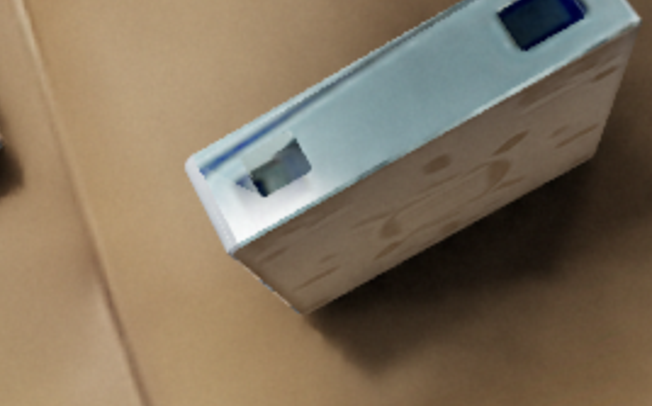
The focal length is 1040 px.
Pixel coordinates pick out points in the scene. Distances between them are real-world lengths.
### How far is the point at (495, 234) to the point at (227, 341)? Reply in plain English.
The direct distance between the point at (495, 234) and the point at (227, 341) works out to 3.0 inches.

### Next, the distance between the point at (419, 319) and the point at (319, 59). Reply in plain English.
distance from the point at (419, 319) to the point at (319, 59) is roughly 3.0 inches

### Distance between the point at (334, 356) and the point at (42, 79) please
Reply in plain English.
The straight-line distance between the point at (334, 356) and the point at (42, 79) is 4.7 inches.

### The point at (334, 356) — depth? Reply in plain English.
The point at (334, 356) sits 10.7 inches from the camera.

